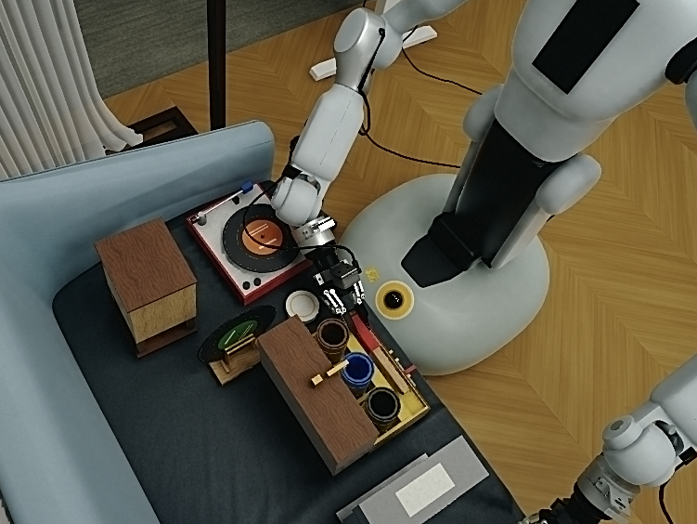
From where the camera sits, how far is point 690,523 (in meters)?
1.68

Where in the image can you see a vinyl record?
(223,337)

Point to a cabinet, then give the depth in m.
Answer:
(143, 303), 1.050 m

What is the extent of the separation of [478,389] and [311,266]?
65.6 cm

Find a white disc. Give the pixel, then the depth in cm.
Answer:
(301,299), 133.9 cm

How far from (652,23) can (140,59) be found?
1.74 meters

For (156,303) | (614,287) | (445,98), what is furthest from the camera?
(445,98)

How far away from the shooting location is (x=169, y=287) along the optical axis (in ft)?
3.52

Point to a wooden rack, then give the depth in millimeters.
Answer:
[222, 366], 1243 millimeters

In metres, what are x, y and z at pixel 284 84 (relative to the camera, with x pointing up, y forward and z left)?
(0.635, 2.180, 0.230)

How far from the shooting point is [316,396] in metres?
1.06

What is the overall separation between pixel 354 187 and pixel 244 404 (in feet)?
3.17

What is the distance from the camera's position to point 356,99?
1222 mm

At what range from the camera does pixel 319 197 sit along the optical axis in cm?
125.3

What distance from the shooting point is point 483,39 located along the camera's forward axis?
2456mm

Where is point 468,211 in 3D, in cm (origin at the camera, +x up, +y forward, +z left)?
(11.9, 147.3, -27.7)

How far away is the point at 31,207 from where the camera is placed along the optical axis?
1.10 meters

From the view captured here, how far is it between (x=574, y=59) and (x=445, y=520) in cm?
83.4

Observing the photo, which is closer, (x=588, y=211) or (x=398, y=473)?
(x=398, y=473)

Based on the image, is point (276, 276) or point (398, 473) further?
point (276, 276)

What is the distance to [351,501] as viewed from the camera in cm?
117.4
